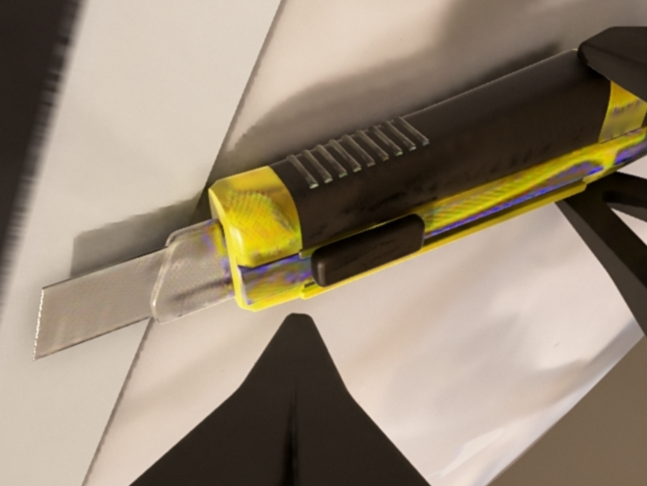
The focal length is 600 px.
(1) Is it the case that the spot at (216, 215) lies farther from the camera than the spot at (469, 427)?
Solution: No.
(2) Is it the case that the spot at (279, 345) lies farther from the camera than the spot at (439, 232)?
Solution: No.
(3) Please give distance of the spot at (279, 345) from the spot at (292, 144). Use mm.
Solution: 55 mm.
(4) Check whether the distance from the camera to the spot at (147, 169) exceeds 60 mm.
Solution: Yes.
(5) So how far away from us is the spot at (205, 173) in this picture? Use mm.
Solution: 124 mm.
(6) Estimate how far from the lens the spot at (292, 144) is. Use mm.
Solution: 135 mm.
